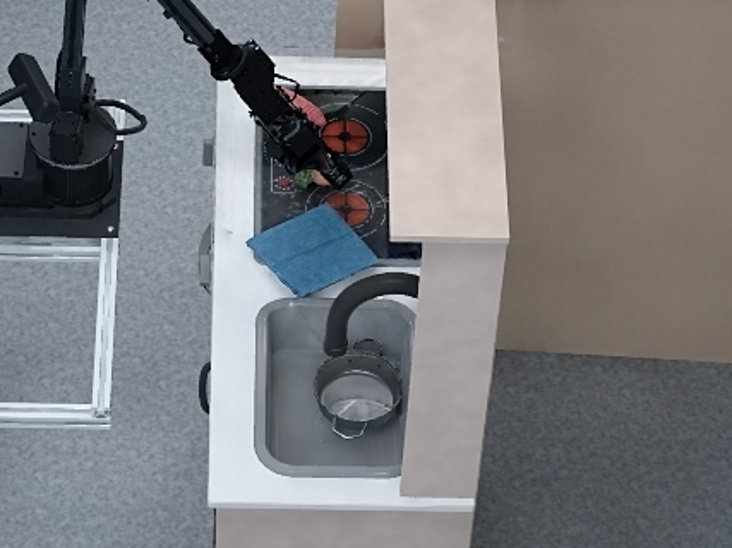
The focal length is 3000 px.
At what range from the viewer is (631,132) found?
151.06 inches

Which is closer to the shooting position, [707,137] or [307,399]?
[307,399]

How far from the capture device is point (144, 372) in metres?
4.130

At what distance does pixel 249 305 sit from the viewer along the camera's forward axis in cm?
333.1

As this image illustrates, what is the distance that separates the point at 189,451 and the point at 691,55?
881 mm

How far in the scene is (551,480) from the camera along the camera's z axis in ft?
13.263

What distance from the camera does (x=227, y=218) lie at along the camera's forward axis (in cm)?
341.4

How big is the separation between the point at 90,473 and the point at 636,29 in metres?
0.958

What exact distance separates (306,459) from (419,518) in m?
0.156

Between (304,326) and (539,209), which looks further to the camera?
(539,209)

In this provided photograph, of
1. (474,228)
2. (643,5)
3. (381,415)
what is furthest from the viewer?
(643,5)

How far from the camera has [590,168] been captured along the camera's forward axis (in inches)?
153.19

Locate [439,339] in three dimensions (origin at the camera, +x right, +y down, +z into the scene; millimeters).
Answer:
(73, 65, 2970)

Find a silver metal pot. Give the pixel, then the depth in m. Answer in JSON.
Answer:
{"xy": [374, 381], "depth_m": 3.349}

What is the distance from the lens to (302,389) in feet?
10.954

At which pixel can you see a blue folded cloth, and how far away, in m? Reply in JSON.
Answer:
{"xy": [319, 242], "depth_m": 3.381}

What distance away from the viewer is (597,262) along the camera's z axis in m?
4.032

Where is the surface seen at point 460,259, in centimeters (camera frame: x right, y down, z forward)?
(9.0, -1.4, 287.8)

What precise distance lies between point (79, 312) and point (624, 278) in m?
0.765
